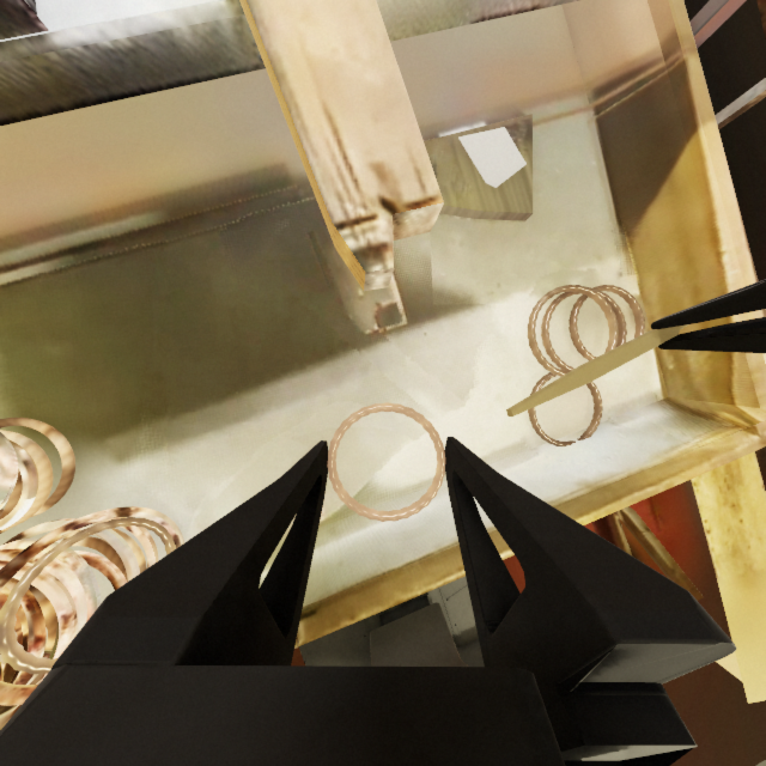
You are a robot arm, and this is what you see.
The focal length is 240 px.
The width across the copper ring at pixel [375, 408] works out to 54 mm.
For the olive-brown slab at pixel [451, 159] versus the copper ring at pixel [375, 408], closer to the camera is the copper ring.
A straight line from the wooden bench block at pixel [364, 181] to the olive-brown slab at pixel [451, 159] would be 150 mm long.
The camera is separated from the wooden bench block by 57 mm.
